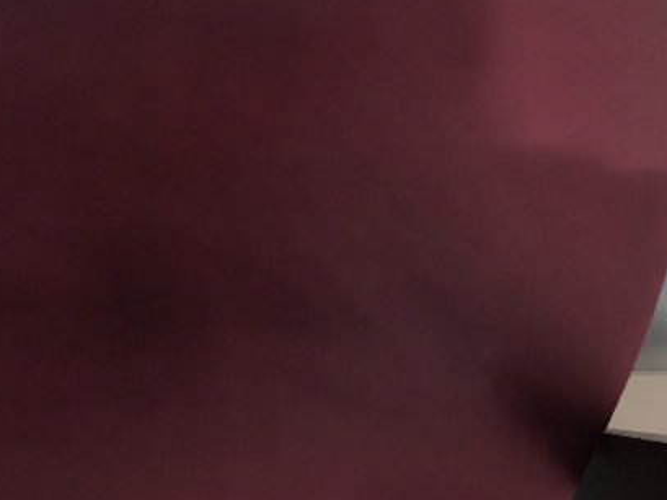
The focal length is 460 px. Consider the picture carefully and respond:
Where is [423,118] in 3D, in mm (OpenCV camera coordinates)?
(12, -18, 59)

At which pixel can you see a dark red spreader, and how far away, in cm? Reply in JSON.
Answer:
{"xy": [167, 197], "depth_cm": 6.0}

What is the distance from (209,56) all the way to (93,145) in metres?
0.020

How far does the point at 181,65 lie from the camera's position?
61mm

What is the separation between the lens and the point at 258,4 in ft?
0.199

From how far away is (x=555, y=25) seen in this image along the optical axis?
0.192ft

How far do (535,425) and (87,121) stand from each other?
0.228 ft

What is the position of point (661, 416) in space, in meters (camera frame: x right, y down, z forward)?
(0.083, 0.041, 0.122)

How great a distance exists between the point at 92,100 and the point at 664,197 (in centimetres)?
7.5

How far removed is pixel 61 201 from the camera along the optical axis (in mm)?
60

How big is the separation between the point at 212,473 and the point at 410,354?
28mm

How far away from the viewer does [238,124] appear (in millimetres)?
60

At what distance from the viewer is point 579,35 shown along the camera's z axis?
5.8 cm

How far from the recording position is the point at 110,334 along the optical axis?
59 millimetres

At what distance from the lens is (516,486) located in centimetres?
5.8
